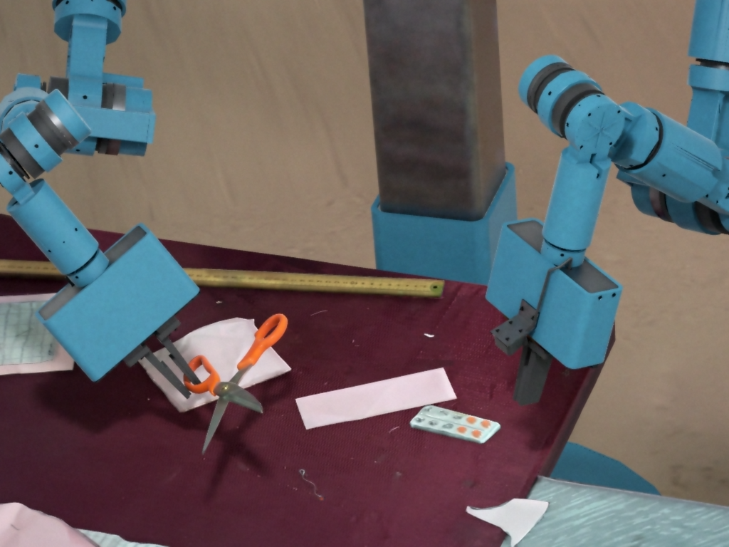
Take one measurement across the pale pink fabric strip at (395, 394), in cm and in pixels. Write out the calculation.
Real size ≈ 16.2 cm
Opposite edges: (301, 414), (449, 383)
Size in the image = √((449 - 301)² + (414 - 383)²) = 151 px
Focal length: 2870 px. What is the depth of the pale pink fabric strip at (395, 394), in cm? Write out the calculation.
Distance = focal length × real size / size in the image = 2870 × 16.2 / 151 = 307.9 cm
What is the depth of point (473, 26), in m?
3.17
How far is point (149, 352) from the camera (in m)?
2.90
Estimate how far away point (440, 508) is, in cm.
286.5
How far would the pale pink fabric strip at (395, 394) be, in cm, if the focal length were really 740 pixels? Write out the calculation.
Distance = focal length × real size / size in the image = 740 × 16.2 / 151 = 79.4 cm
